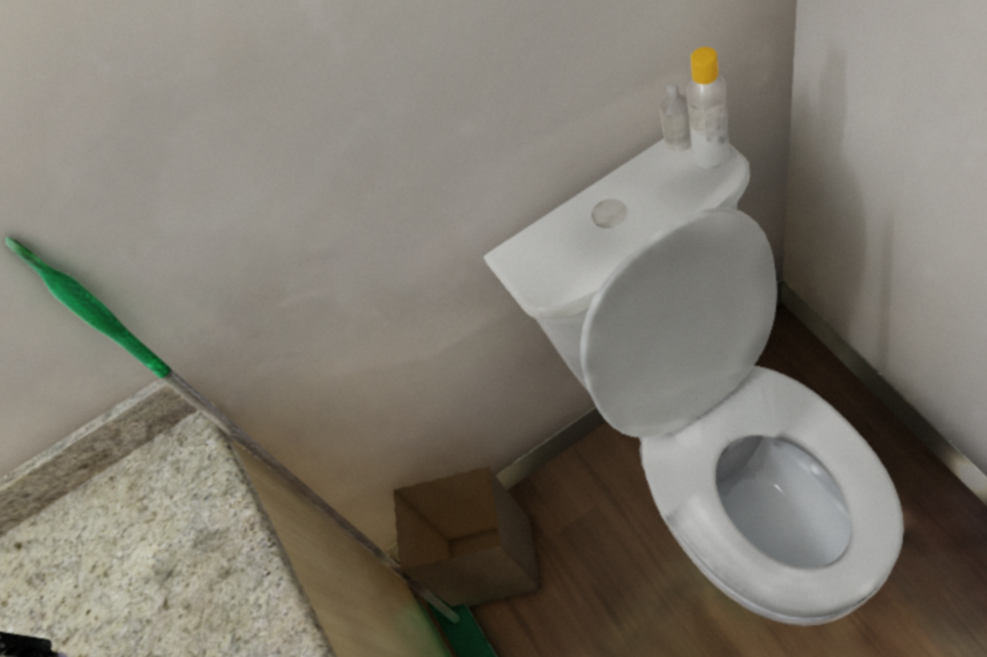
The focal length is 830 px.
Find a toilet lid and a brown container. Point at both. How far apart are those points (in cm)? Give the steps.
Toilet lid: pixel (697, 293), depth ≈ 132.3 cm
Brown container: pixel (472, 500), depth ≈ 181.9 cm
Difference in the image plane ≈ 58.1 cm
Depth difference = 181.9 - 132.3 = 49.6 cm
Distance = √(difference in the image plane² + depth difference²) = √(58.1² + 49.6²) = 76.4 cm
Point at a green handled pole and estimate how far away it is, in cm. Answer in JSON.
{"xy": [96, 314], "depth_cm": 99.9}
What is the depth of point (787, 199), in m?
1.793
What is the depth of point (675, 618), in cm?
183.2
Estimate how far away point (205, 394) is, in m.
1.250
